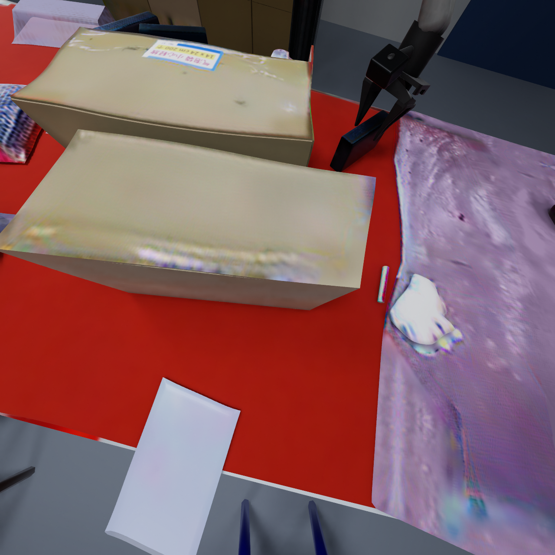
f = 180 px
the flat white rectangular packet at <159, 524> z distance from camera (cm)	21.9
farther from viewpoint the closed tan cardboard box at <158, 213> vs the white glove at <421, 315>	white glove
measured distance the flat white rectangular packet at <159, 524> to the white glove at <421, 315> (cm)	48.2
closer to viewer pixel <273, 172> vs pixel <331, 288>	pixel <331, 288>
